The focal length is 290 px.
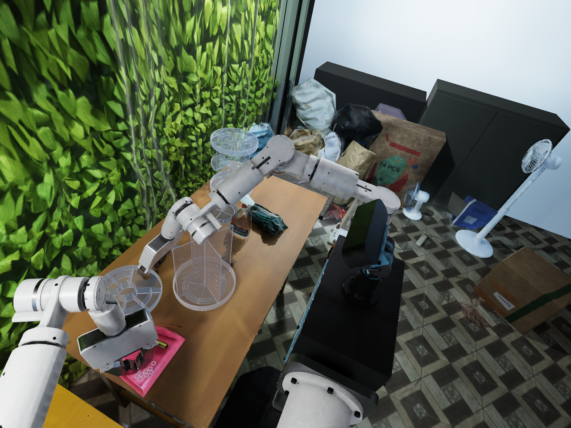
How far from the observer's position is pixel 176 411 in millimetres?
829

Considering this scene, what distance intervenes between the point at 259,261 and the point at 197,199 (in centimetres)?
49.0

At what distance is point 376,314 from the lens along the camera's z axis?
22.48 inches

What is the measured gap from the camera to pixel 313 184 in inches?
35.61

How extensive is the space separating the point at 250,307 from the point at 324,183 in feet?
1.82

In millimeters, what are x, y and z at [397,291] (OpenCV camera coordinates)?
(238, 165, 621)

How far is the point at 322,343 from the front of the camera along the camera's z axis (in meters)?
0.51

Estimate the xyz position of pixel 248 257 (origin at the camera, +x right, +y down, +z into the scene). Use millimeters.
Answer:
(-161, 190, 1279)

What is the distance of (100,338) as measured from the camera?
2.177 feet

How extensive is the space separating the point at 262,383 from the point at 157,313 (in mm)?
812

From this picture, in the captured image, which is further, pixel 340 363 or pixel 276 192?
pixel 276 192

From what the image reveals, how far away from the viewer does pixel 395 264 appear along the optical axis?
0.68 metres

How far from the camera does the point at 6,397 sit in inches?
15.99

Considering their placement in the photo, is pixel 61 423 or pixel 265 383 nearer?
pixel 61 423

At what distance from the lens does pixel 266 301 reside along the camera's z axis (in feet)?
3.73

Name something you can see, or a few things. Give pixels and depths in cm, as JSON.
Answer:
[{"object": "clear plastic container", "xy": [204, 274], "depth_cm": 109.2}, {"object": "pink dustpan", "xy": [166, 335], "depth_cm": 97.3}, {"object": "green plaid cloth", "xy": [270, 222], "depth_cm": 136.9}]

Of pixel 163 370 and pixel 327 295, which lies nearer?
pixel 327 295

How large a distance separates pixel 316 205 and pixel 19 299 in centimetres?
130.8
